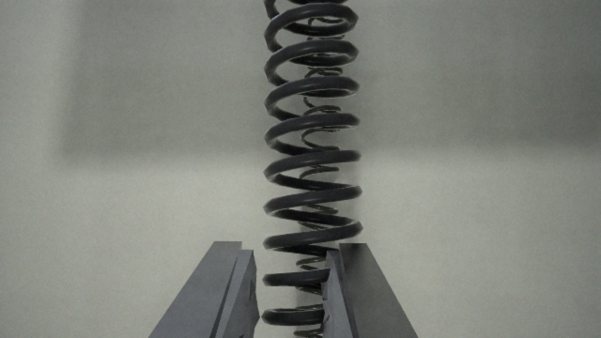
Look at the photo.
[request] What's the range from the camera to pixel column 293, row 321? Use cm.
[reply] Relative to the camera, pixel column 293, row 321 sits at a depth of 6.2 cm.
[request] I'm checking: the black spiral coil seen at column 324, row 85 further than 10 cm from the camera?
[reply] nope
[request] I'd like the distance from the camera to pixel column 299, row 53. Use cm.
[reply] From where the picture was taken, pixel column 299, row 53 is about 6.6 cm away.
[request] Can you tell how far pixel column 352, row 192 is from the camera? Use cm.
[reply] Measured from the camera, pixel column 352, row 192 is 6.6 cm away.
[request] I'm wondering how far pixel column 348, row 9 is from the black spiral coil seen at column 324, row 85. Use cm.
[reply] The distance of the black spiral coil seen at column 324, row 85 from pixel column 348, row 9 is about 1.4 cm.
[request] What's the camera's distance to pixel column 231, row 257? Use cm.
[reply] Pixel column 231, row 257 is at a depth of 6.2 cm.
